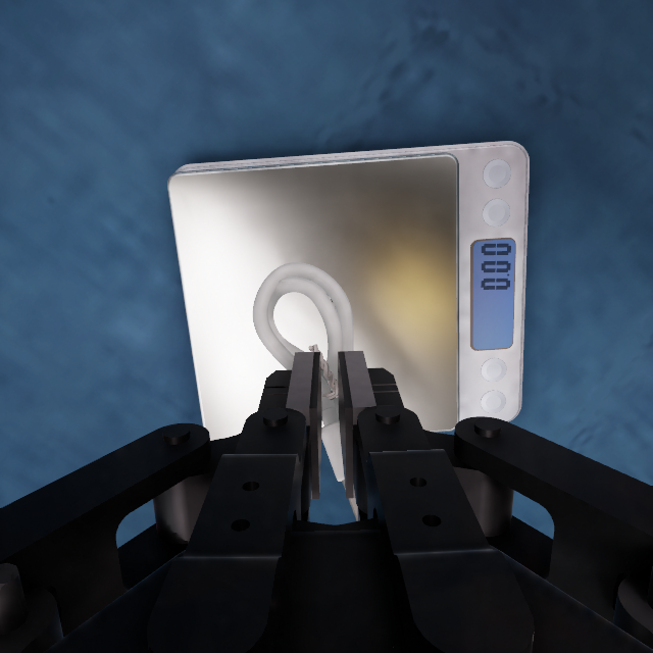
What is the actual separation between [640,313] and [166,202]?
0.597 feet

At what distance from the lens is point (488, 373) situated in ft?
0.722

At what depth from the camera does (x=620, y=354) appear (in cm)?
23.0

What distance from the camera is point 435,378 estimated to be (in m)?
0.214

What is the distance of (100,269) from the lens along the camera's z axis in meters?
0.221

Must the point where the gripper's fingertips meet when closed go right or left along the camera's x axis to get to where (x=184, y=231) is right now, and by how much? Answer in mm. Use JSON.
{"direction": "left", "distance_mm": 49}

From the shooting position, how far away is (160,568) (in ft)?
0.261

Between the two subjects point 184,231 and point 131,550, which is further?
point 184,231

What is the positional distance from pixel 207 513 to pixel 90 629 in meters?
0.019

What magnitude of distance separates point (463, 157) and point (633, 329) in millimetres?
97

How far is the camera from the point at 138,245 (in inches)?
8.59

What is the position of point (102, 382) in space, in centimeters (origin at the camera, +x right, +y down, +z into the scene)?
(-8.9, 2.2, 23.5)

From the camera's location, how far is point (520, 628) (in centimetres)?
5.7

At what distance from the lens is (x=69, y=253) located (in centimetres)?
21.9

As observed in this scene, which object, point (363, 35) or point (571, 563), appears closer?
point (571, 563)

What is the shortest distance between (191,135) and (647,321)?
183mm

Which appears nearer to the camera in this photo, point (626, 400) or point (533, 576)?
point (533, 576)

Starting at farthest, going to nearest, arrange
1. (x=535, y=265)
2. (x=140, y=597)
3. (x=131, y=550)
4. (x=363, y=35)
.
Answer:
(x=535, y=265) → (x=363, y=35) → (x=131, y=550) → (x=140, y=597)

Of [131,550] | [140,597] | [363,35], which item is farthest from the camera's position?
[363,35]

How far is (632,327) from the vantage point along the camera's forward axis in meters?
0.226

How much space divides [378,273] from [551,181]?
0.234 feet

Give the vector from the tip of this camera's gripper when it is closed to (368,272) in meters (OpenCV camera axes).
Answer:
(0.014, -0.036, 0.047)

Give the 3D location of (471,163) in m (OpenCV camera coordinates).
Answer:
(0.049, -0.054, 0.198)

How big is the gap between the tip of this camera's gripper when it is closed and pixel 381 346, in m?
0.059

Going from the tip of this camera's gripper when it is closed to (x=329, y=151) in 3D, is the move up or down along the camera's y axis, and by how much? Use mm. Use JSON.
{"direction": "up", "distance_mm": 80}

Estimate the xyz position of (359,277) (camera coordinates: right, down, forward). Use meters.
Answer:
(0.011, -0.017, 0.203)
